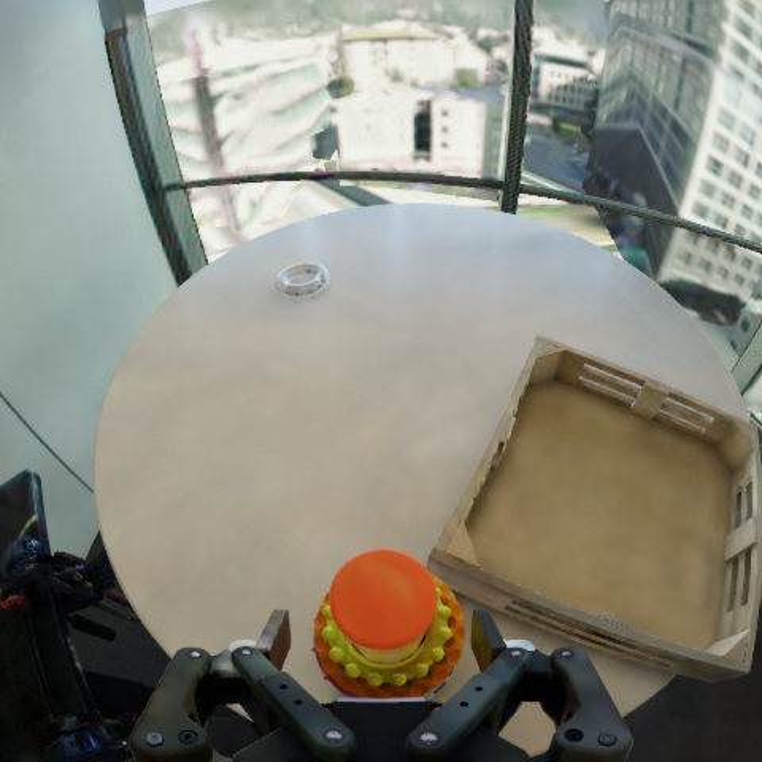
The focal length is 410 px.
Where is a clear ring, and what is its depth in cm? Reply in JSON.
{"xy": [288, 273], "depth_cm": 60.2}
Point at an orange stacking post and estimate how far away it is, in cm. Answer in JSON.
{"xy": [375, 584], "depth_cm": 13.5}
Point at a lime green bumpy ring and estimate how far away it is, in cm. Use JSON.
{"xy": [343, 656], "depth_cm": 16.9}
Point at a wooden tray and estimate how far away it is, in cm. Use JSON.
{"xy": [572, 491], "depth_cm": 35.5}
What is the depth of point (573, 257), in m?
0.660
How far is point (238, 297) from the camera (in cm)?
59.7
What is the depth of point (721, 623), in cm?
23.5
